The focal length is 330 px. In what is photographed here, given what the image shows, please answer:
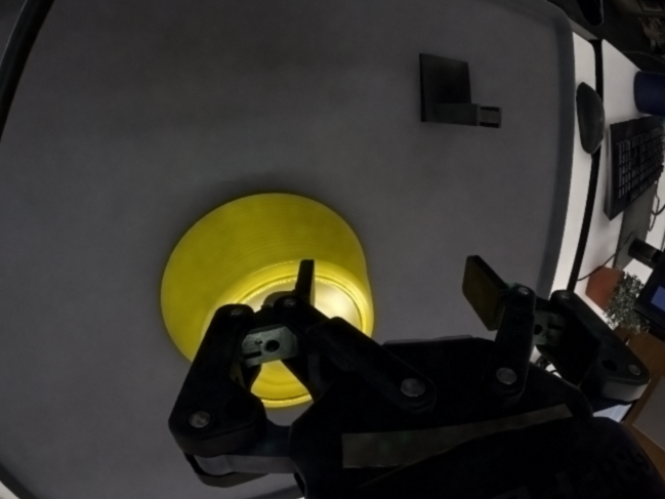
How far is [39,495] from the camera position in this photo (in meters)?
0.227

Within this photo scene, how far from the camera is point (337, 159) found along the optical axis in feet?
0.808

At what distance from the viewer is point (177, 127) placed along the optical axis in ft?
0.631

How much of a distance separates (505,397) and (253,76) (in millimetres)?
224

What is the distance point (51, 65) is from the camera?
0.137 meters

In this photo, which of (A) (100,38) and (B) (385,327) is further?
(B) (385,327)

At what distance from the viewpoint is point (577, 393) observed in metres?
0.068

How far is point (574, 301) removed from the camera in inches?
4.21

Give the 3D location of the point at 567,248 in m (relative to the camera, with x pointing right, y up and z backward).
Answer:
(0.391, 0.002, -0.455)

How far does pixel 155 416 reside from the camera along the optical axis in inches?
10.21

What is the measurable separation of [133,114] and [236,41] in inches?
3.31

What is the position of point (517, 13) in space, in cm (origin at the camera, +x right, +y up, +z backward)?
(21.1, 26.3, -26.4)

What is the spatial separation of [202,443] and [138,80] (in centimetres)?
21.1

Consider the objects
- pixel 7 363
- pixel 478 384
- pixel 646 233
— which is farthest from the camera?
pixel 646 233

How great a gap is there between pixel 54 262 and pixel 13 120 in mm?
109

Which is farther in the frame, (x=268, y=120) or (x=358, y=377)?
(x=268, y=120)

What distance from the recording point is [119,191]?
18.9cm
